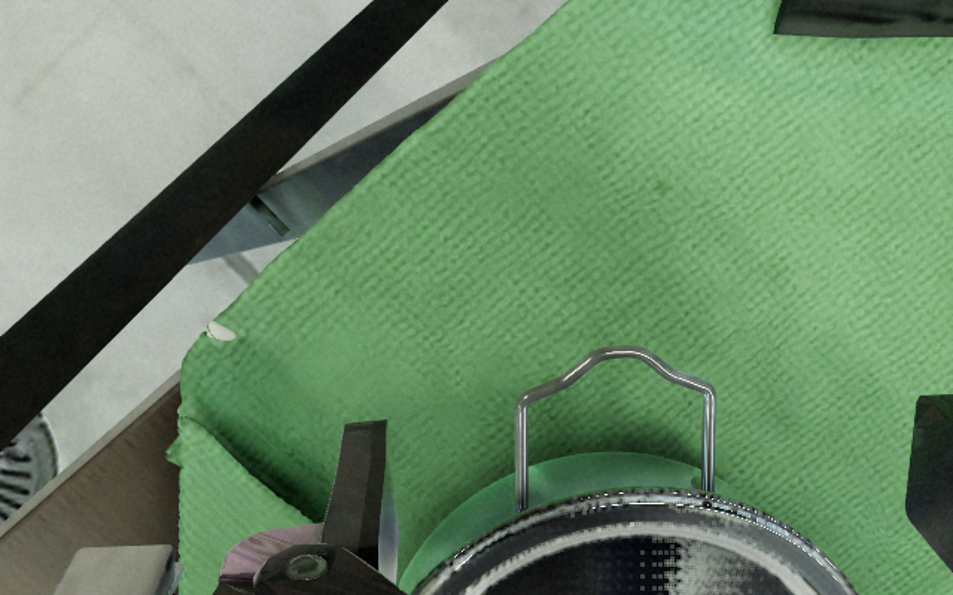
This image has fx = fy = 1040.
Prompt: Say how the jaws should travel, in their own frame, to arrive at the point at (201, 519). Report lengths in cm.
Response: The gripper should go 7.9 cm to the left, 3.0 cm down and 2.6 cm forward.

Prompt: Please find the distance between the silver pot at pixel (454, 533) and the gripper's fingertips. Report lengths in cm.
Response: It measures 4.6 cm.

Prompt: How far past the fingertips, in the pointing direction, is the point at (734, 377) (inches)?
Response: Still 1.4 in.

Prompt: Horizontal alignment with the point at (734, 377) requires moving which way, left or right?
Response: It's right for the point at (734, 377).

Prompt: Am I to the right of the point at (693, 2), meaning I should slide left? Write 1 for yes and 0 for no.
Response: 0

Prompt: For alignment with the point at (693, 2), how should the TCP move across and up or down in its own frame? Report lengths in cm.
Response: The alignment correction needed for the point at (693, 2) in gripper coordinates is 1.2 cm to the right and 6.7 cm up.

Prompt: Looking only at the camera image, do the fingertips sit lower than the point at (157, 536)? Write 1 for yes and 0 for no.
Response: 0.

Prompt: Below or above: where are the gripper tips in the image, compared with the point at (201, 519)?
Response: In the image, the gripper tips are above the point at (201, 519).

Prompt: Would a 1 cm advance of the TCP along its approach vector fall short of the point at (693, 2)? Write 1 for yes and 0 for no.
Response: 1

